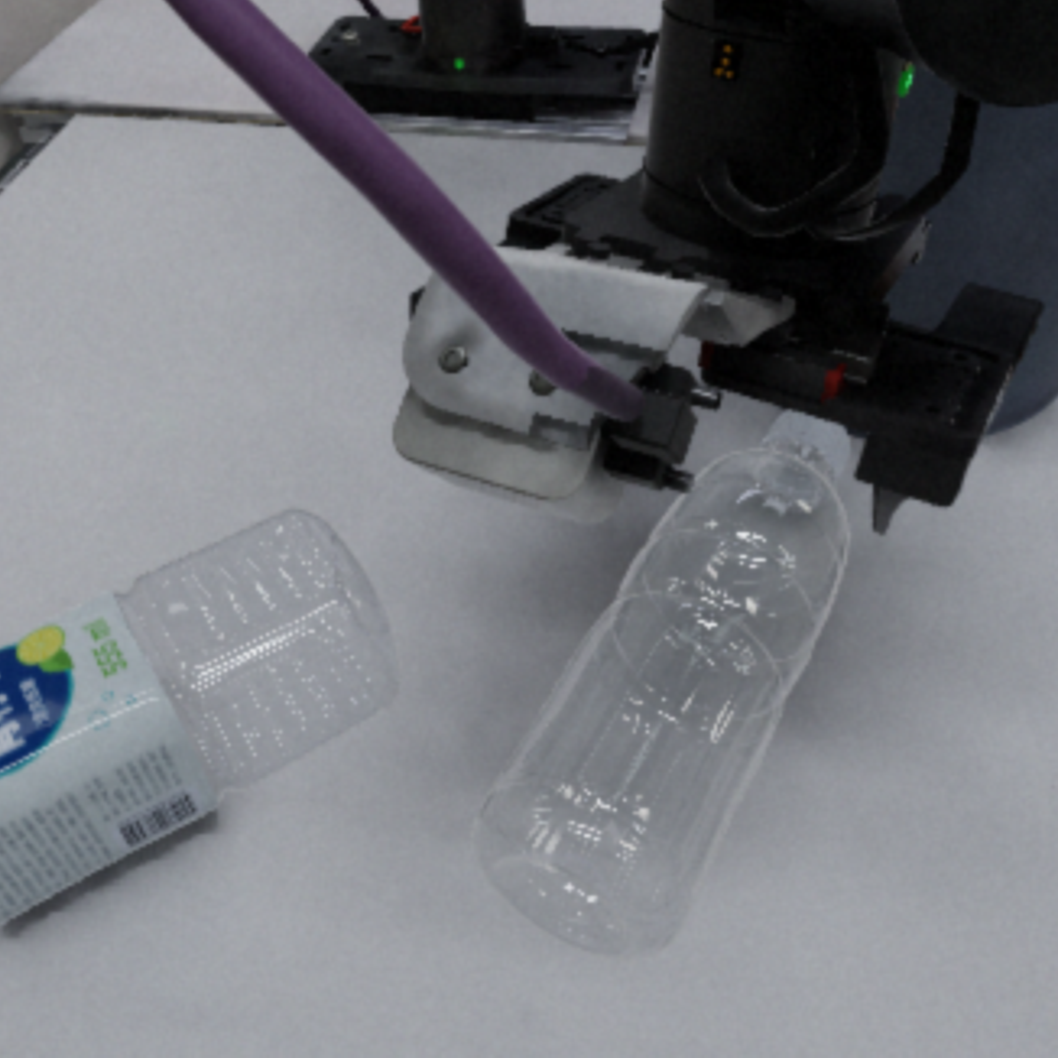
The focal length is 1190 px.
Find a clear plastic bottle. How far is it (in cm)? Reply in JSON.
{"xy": [40, 777], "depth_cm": 33.1}
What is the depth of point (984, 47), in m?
0.183
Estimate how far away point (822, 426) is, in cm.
43.4
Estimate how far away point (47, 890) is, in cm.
35.4
